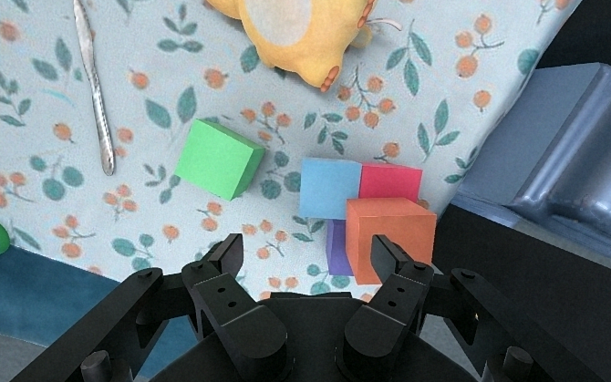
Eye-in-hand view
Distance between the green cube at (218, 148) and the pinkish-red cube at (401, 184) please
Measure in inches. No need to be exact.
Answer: It comes to 9 inches.
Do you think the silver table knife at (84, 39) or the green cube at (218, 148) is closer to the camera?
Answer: The green cube is the nearer one.
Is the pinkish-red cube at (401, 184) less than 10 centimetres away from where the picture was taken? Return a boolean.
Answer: False
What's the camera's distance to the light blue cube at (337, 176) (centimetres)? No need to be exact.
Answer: I'd say 25 centimetres.
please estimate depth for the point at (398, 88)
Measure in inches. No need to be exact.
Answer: The point at (398, 88) sits about 12 inches away.
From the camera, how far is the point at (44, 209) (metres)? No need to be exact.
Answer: Close to 0.35 metres.
